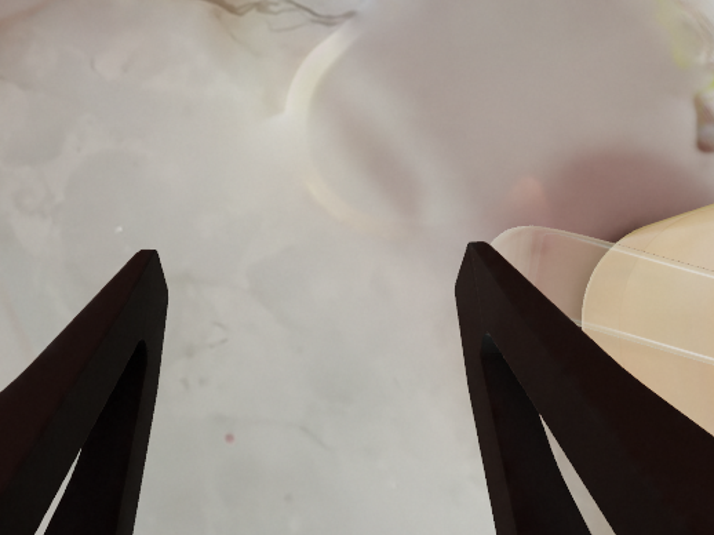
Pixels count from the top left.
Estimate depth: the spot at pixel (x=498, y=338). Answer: 8.3 centimetres
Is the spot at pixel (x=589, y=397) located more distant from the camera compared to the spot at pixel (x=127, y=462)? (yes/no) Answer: No
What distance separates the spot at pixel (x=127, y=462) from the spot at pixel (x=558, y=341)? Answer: 6.5 centimetres
